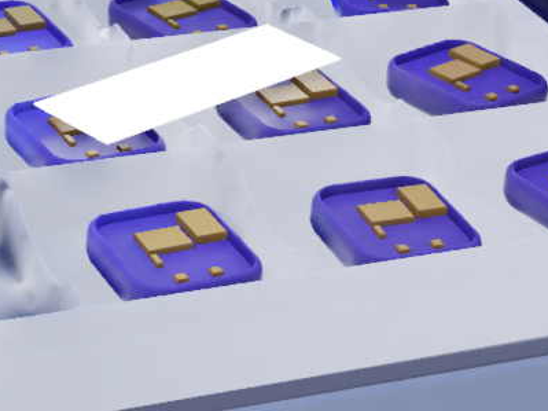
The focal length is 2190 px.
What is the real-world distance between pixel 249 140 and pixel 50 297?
8.4 centimetres

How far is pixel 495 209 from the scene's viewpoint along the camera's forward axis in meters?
0.56

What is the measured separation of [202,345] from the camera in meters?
0.49

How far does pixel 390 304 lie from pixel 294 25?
14.4 centimetres

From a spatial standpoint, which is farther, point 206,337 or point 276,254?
point 276,254

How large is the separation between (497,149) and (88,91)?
111 millimetres

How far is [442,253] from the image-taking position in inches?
20.18

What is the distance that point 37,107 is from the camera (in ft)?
1.91

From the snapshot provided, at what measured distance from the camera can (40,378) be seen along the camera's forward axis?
1.562 feet

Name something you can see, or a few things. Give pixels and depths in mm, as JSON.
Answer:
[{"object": "white label", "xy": [100, 109], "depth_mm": 569}]

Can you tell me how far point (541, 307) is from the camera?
523 mm

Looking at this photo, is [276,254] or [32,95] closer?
[276,254]

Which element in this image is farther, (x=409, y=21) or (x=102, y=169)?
(x=409, y=21)

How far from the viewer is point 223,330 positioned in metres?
0.49

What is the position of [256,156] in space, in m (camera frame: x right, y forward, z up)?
(-0.005, 0.559, 0.013)

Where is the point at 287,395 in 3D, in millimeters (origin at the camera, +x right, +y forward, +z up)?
(3, 517, -45)

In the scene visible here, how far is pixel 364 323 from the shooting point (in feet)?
1.66

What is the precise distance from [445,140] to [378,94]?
47mm
